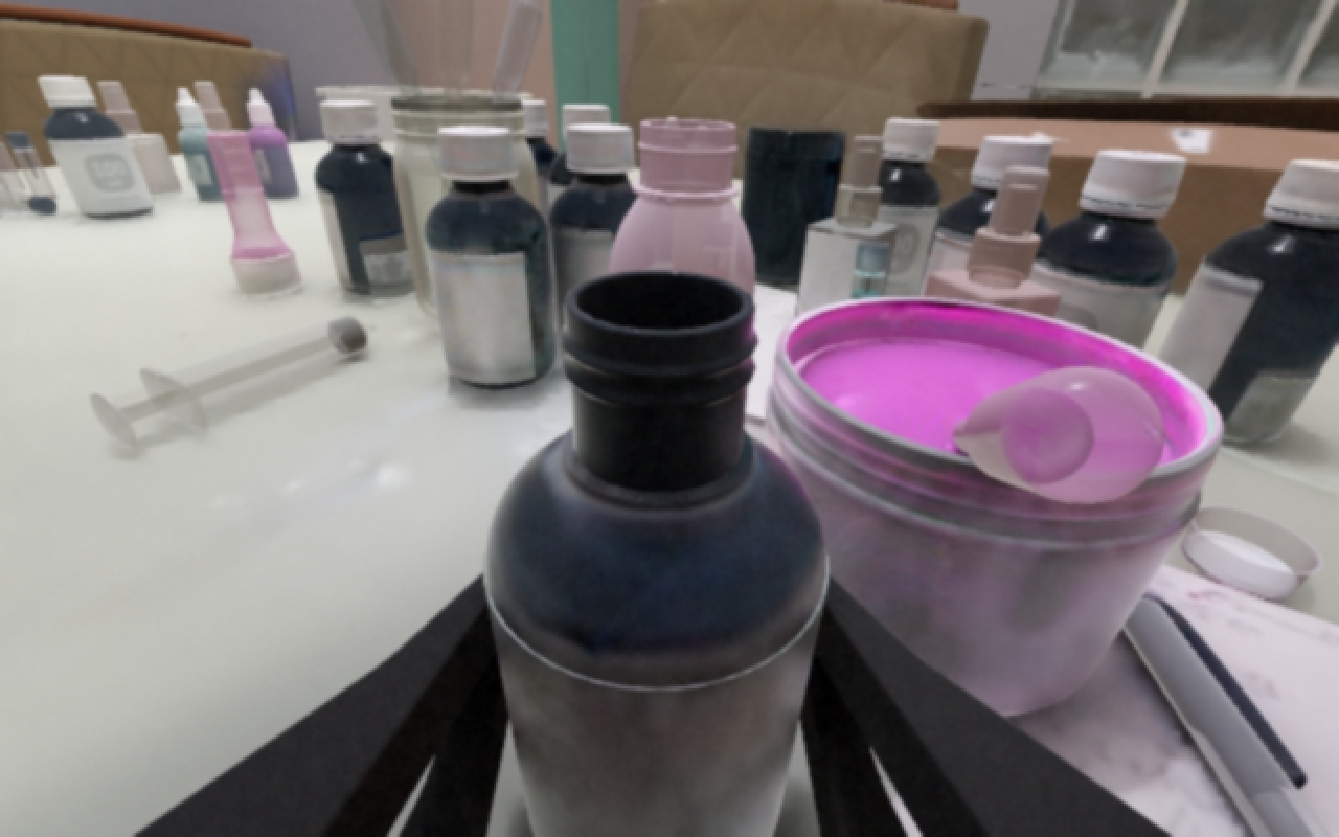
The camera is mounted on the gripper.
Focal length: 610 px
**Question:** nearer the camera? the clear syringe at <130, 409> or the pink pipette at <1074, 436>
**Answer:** pink pipette

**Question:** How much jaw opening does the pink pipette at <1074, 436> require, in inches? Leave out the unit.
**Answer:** 0.5

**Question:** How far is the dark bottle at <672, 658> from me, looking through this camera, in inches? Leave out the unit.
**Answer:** 2.6

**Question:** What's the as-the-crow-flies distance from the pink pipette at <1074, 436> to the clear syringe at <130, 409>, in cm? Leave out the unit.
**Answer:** 27.6

